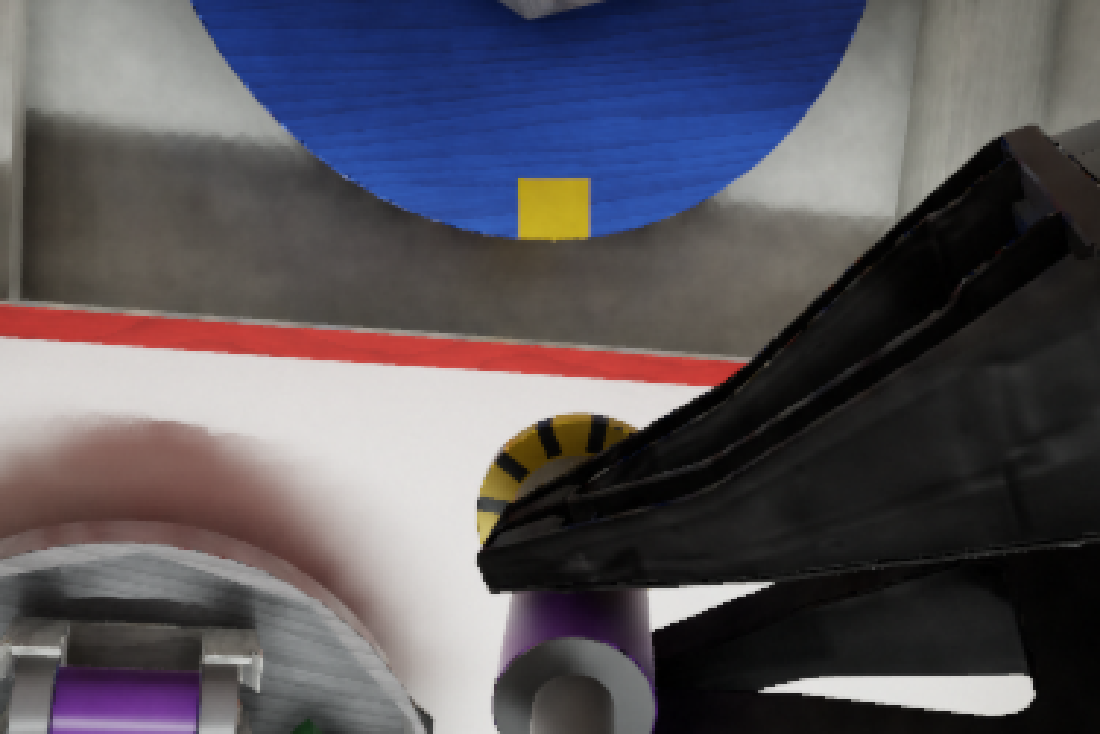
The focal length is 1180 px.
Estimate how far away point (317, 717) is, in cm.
29.5
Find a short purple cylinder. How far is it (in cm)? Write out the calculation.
Location: (112, 712)
Edges: (9, 705), (236, 709)
Size in pixels = sqrt((236 - 9)^2 + (709 - 705)^2) = 227 px
Actual size ≈ 4.6 cm
Depth = focal length * actual size / size in pixels = 1180 * 4.6 / 227 = 23.9 cm
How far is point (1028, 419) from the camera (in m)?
0.09
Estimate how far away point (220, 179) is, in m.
0.28
